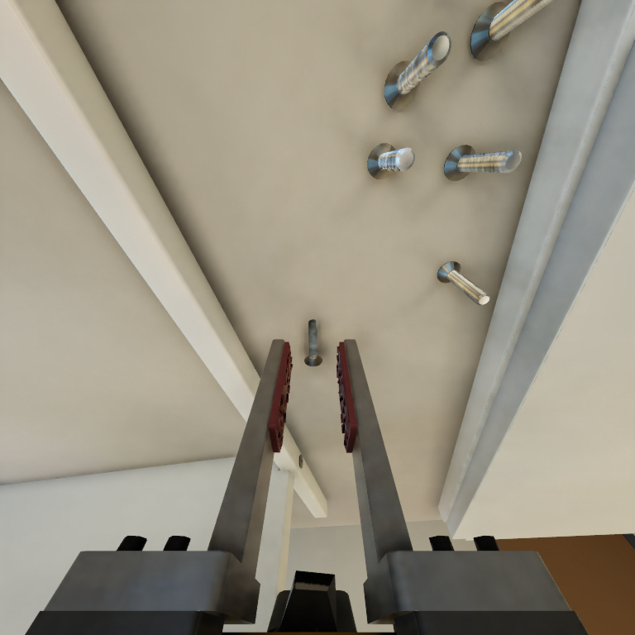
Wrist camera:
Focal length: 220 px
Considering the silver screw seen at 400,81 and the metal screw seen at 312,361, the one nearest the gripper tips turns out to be the metal screw.
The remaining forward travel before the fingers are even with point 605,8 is 0.009 metres.
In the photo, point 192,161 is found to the left of the gripper.
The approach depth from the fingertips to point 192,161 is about 0.019 metres.
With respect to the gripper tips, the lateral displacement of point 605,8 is 0.071 metres to the right.
